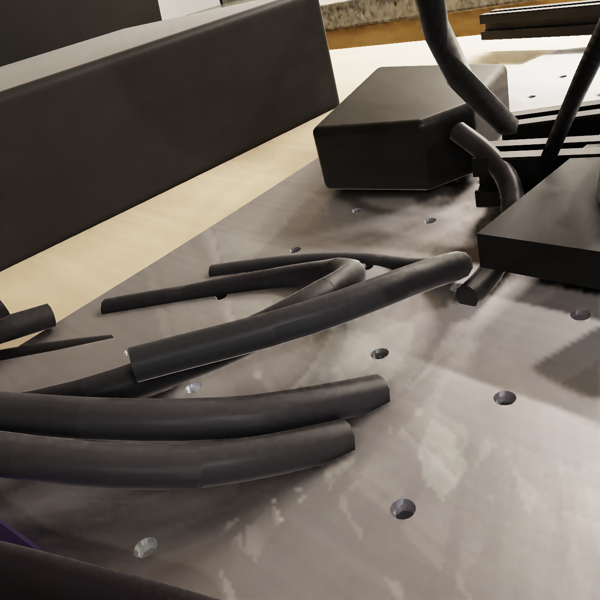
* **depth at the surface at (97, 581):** 9.3 cm.
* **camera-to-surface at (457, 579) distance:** 10.8 cm.
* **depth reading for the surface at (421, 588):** 10.8 cm.
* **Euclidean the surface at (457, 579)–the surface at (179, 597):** 5.1 cm.
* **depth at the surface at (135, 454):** 12.8 cm.
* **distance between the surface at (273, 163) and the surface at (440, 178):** 15.4 cm.
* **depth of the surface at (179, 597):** 8.9 cm.
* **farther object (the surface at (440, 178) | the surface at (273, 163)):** The surface at (273, 163).
